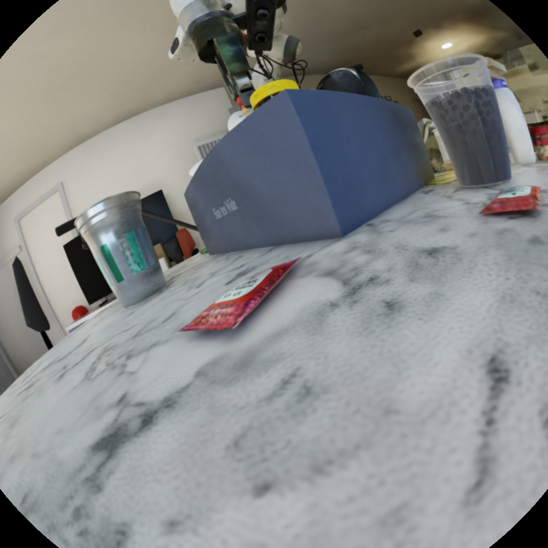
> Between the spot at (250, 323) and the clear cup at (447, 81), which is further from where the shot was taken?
the clear cup at (447, 81)
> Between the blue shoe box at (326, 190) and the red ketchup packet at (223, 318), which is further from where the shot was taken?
the blue shoe box
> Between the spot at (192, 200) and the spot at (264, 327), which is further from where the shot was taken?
the spot at (192, 200)
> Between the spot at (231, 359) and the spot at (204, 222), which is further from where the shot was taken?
the spot at (204, 222)
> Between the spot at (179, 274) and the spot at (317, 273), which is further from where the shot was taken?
the spot at (179, 274)
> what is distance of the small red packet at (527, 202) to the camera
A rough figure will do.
7cm
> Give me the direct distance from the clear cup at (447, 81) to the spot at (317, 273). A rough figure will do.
21cm
